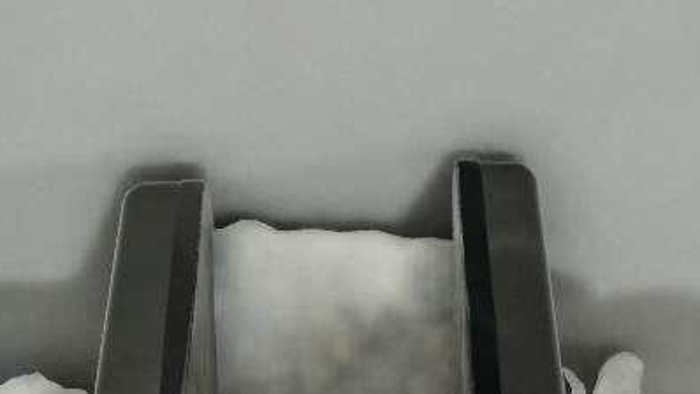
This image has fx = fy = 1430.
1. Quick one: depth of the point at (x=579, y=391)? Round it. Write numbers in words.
Thirteen centimetres
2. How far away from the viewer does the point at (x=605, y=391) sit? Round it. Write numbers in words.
Thirteen centimetres
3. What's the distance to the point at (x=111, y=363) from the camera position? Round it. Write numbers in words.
Ten centimetres
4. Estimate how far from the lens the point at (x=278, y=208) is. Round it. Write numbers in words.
Twelve centimetres
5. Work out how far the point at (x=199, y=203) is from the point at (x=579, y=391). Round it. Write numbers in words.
Four centimetres
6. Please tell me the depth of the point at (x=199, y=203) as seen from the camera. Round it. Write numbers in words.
Eleven centimetres
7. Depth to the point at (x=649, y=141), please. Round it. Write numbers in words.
Eleven centimetres
